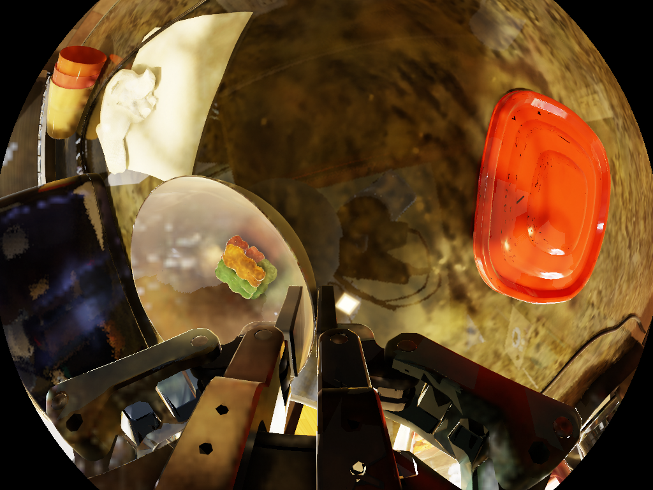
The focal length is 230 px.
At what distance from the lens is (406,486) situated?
21 millimetres

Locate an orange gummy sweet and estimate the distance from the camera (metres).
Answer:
(256,273), 0.134 metres

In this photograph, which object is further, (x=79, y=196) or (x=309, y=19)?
(x=79, y=196)

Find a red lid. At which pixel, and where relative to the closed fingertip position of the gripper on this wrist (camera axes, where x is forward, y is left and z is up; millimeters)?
(527, 220), offset (8, -145, 45)

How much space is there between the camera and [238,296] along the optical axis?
0.160 metres

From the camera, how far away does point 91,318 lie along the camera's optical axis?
0.425ft

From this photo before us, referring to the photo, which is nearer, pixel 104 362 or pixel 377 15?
pixel 377 15

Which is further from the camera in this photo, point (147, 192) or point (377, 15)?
point (147, 192)

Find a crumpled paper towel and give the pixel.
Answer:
(121, 109)

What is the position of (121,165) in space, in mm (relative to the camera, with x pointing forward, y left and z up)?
(148, 195, 76)

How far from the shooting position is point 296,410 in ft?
2.119

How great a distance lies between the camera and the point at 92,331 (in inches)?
5.03

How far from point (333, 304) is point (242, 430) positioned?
6.0 cm

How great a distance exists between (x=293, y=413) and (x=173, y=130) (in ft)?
2.698

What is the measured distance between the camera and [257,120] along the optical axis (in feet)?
0.437

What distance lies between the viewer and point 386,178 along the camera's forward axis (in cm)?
13.1

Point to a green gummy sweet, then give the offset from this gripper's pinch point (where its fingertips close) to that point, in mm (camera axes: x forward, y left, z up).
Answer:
[233,279], offset (33, 53, 6)

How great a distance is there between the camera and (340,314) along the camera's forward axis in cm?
15.9

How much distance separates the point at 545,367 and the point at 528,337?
0.248 feet

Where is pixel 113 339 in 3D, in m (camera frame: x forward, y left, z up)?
(0.150, 0.218, -0.096)

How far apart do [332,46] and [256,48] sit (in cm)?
5.6
